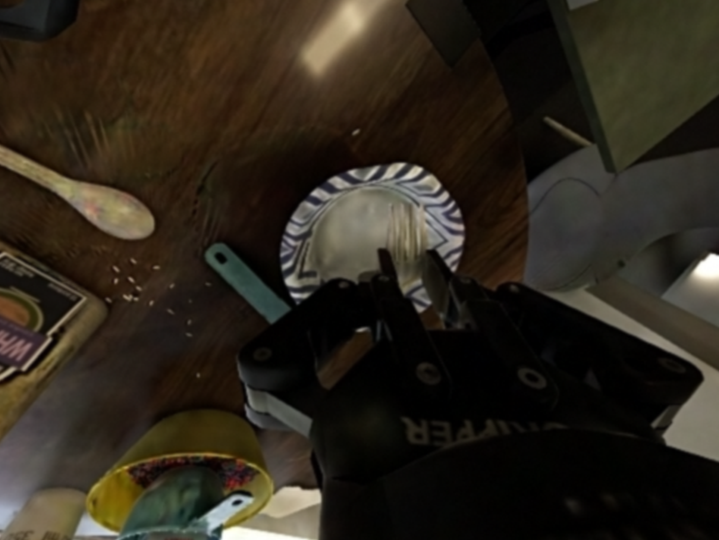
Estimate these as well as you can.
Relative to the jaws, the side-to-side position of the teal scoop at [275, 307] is 99 mm left.
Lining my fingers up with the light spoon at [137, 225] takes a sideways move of 191 mm left.
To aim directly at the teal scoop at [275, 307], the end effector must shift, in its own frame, down.
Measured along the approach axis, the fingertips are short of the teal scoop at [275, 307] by 43 mm.
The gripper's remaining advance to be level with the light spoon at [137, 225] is 34 mm.
